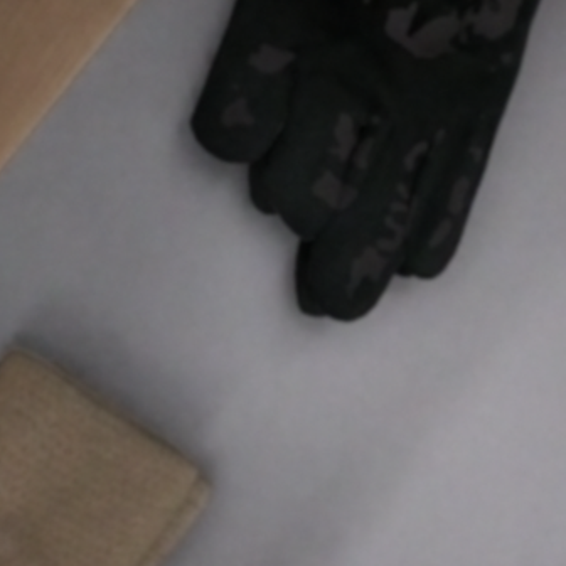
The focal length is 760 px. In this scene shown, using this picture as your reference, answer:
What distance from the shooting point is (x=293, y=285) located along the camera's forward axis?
0.904 ft

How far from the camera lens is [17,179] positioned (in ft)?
0.909

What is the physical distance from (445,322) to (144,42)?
0.143 m

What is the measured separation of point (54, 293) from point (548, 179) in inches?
7.17

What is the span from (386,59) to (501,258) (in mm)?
81

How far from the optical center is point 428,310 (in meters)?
0.275

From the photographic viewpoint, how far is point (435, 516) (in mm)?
271

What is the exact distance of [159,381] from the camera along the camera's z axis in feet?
0.898

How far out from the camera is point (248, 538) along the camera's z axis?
27.1 cm

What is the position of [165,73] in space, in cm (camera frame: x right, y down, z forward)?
(-3.9, -7.1, 27.9)

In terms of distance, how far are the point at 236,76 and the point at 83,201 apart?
0.227 ft

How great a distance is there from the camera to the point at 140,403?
0.897ft

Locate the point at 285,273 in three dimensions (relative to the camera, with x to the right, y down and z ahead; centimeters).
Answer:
(0.1, -0.3, 27.6)

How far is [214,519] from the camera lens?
27.1 cm

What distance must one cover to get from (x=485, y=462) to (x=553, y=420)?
1.20 inches

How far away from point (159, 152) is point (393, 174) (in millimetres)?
83

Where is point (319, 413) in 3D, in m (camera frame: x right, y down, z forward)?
(0.013, 0.048, 0.273)

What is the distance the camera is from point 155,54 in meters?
0.279
